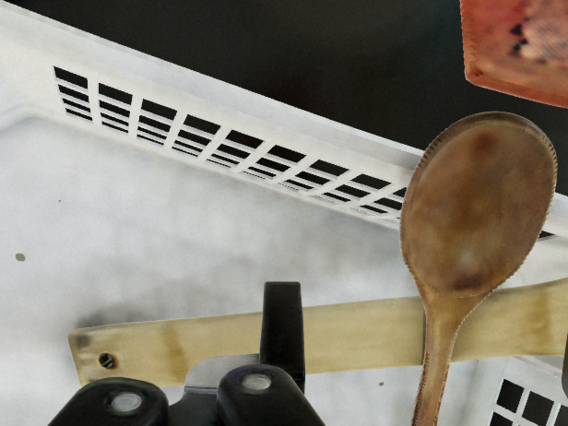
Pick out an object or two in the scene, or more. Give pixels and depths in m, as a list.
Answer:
- dark brown wooden spoon (446, 244): 0.245 m

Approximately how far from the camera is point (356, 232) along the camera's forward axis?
351 mm

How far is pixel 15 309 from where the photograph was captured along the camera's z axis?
1.075 ft

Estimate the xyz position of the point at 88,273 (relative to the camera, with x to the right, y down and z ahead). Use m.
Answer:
(-0.079, 0.024, 0.333)

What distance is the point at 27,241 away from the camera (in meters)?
0.329

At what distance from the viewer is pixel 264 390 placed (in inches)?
4.60

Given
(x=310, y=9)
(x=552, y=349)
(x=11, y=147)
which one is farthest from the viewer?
(x=310, y=9)

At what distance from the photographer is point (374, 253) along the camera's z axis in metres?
0.352

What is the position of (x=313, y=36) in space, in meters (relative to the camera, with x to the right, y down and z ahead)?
(0.012, -0.075, 0.350)

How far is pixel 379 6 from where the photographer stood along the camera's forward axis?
0.355 metres

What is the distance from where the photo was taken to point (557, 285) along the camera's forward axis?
254 millimetres

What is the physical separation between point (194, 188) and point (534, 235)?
0.499 feet

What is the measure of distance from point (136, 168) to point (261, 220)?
0.056 metres

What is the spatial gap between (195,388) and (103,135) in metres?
0.216

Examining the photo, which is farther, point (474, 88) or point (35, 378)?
point (474, 88)

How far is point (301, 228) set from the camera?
347 millimetres

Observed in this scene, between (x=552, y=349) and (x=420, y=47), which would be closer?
(x=552, y=349)

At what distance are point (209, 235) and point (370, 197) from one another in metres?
0.087
